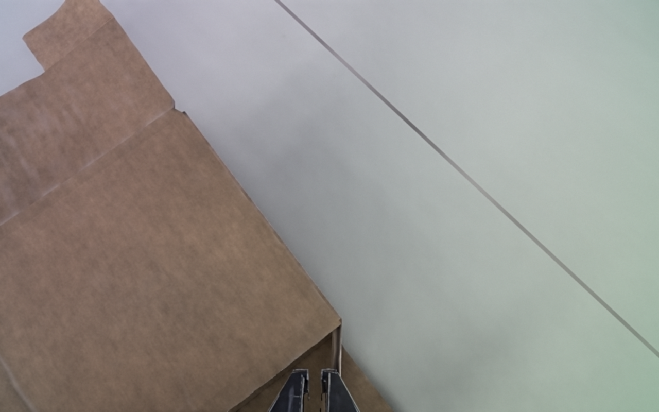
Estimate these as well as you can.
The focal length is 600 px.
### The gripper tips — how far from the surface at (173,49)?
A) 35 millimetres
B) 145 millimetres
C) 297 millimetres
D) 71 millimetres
B) 145 millimetres

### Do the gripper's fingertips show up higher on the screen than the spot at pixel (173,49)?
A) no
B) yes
A) no

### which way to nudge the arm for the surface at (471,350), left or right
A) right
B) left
A) right

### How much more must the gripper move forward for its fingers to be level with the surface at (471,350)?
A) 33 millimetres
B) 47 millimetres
B) 47 millimetres

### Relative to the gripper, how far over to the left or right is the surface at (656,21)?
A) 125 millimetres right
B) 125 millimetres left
A) 125 millimetres right

